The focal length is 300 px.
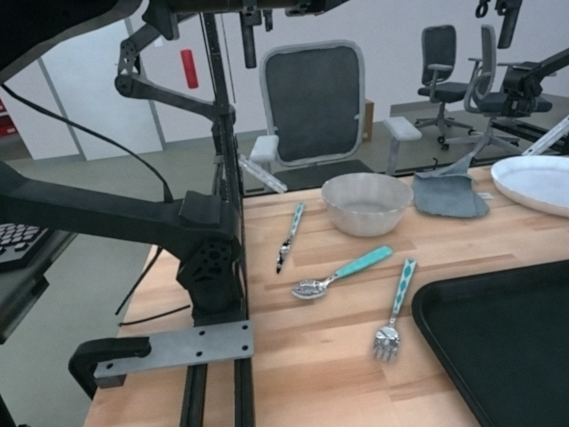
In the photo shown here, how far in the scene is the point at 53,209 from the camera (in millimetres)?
292

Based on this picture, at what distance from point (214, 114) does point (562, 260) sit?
2.584ft

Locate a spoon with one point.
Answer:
[303,291]

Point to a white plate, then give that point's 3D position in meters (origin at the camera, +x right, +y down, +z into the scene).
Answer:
(566, 190), at (0.589, -0.048, 0.652)

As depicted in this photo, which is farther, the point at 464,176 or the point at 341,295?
the point at 464,176

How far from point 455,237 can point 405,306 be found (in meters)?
0.203

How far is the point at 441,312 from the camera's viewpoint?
40.8 cm

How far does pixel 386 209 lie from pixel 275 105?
967mm

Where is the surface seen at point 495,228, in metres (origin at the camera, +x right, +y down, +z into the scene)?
(0.385, 0.027, 0.564)

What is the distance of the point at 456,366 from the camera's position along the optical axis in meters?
0.344

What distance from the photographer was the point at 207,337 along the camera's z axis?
372mm

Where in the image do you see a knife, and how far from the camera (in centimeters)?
(284,245), 55.9 centimeters

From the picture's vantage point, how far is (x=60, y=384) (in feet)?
4.021

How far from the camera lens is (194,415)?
0.299 m

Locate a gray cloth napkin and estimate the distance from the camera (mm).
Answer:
[436,197], 663 mm

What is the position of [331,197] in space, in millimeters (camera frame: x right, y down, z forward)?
(96, -33, 634)

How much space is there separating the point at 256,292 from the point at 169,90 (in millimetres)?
634

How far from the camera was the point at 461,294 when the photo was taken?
0.427 meters

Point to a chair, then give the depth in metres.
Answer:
(311,106), 1.471 metres

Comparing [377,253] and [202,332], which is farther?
[377,253]

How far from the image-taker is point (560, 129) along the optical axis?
30.28 inches

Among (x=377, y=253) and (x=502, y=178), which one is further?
(x=502, y=178)

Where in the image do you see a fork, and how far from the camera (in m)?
[381,335], 0.383 m
